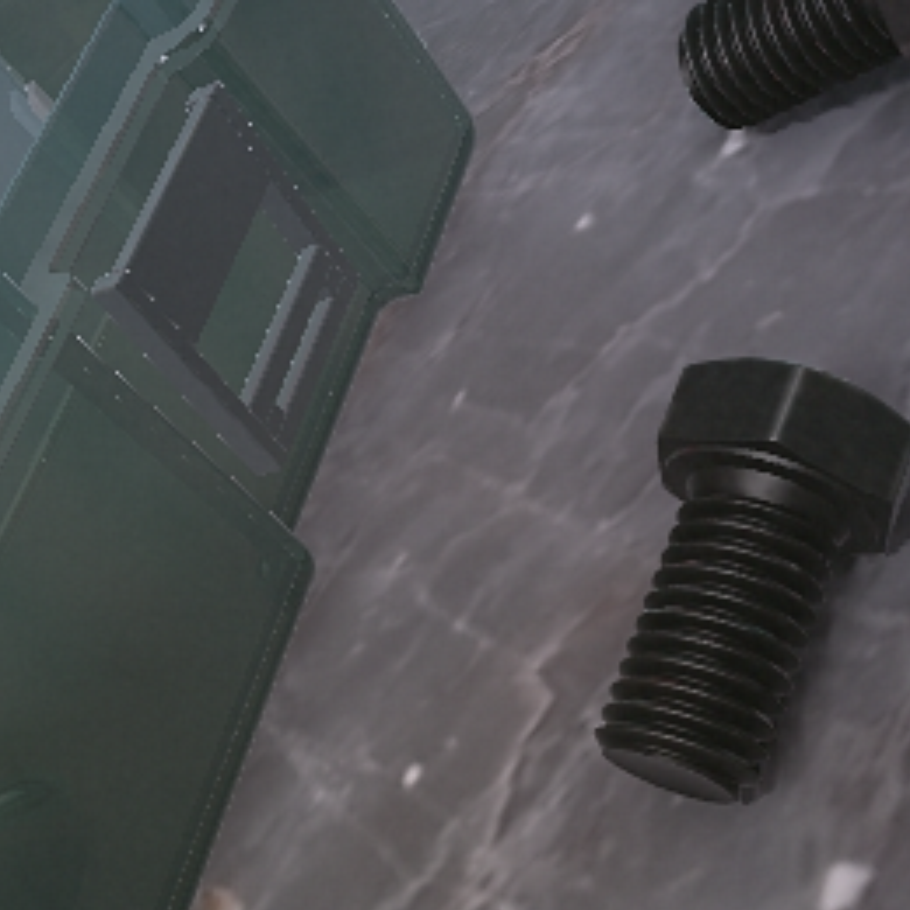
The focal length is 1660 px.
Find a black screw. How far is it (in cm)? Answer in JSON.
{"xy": [806, 453], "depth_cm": 12.8}
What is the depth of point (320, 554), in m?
0.188
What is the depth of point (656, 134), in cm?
19.4
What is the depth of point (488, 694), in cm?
16.0
